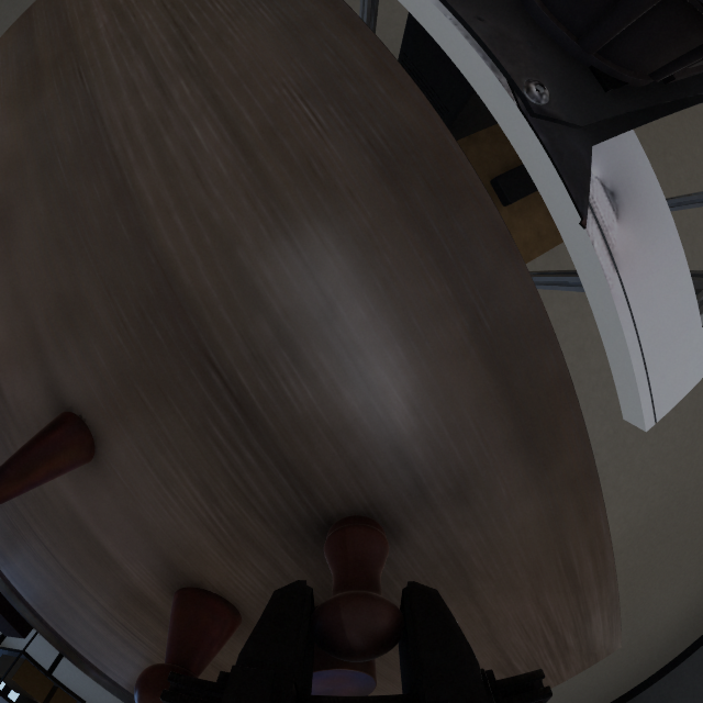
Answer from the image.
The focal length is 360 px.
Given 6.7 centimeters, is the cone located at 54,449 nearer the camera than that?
Nope

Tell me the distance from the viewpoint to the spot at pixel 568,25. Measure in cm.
8.4 centimeters

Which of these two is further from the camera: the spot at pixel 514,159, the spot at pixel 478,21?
The spot at pixel 514,159

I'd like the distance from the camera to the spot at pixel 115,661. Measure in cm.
16.4 centimeters

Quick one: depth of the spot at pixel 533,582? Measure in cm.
14.0 centimeters

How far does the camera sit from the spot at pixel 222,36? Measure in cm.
9.4 centimeters

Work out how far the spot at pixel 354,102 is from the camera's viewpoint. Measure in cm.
10.2 centimeters

